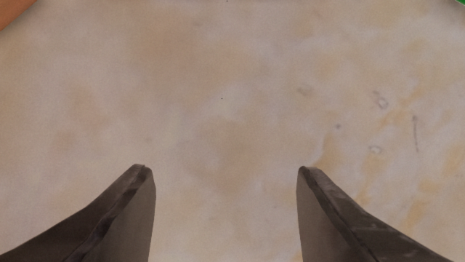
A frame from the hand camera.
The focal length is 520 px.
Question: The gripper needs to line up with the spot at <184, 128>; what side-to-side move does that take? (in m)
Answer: The side offset from the fingertips to the spot at <184, 128> works out to 0.022 m left.

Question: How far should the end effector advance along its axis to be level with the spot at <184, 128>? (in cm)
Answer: The fingertips would draw level with the spot at <184, 128> after a forward move of 8.4 cm.

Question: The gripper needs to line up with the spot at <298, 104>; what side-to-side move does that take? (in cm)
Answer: To be in line with the spot at <298, 104>, the fingertips should slide 3.6 cm right.

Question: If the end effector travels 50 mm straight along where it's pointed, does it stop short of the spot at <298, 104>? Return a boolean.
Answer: True

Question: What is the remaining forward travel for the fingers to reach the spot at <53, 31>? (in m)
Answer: Looking down the gripper's axis, the fingertips are behind the spot at <53, 31> by 0.116 m.

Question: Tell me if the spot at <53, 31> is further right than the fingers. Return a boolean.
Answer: False

